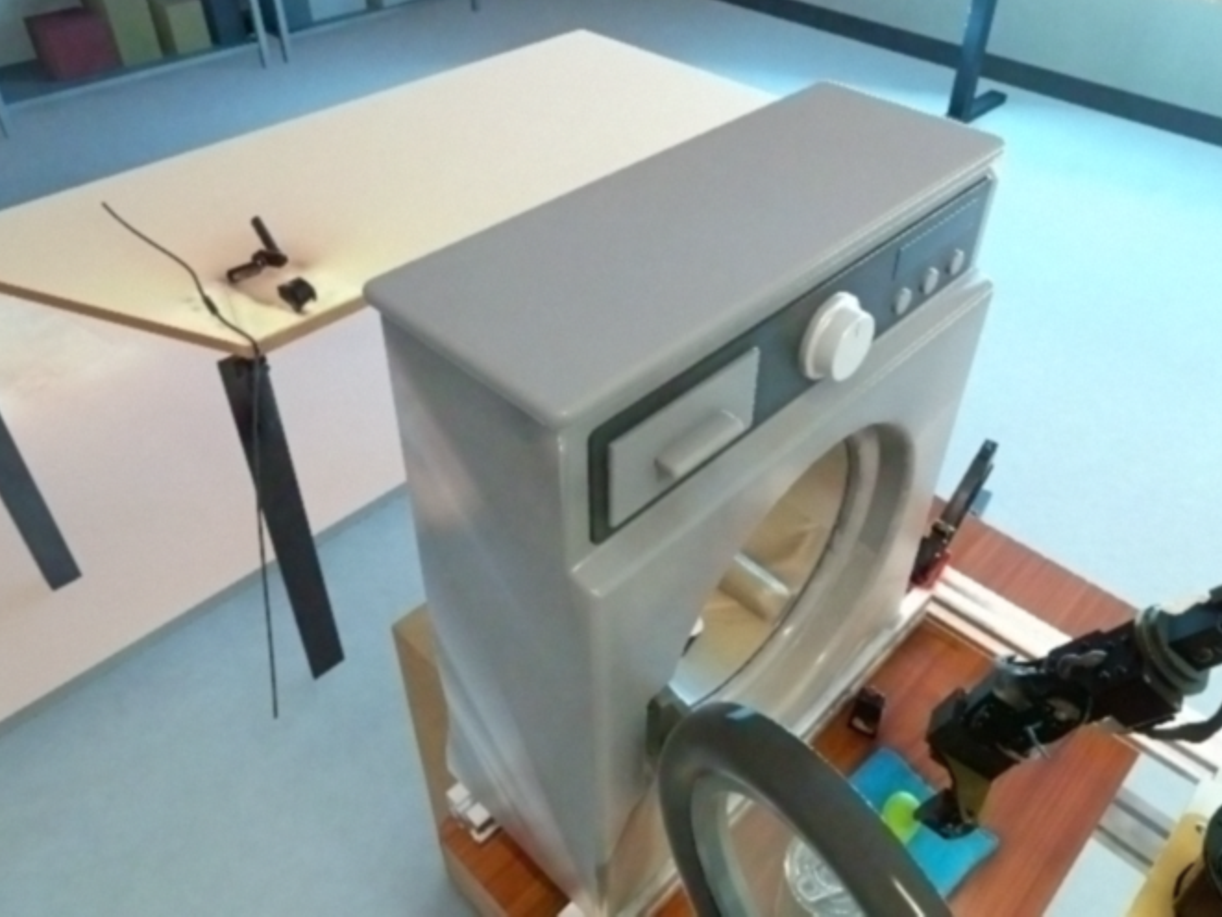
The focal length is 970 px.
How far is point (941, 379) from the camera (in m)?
0.66
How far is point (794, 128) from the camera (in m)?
0.61
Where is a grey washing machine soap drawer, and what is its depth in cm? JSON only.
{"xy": [670, 450], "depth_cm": 44.4}
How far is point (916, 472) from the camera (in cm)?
71.2
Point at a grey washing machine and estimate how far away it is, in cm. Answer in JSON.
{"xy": [694, 239], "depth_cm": 49.5}
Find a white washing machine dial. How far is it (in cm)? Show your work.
Pixel: (827, 337)
Edge pixels: (817, 378), (856, 299)
Span in the image = √((856 - 817)² + (378 - 299)²) = 88 px
True span ≈ 4.8 cm
Depth = focal length · true span / span in the image = 970 · 4.8 / 88 = 52.9 cm
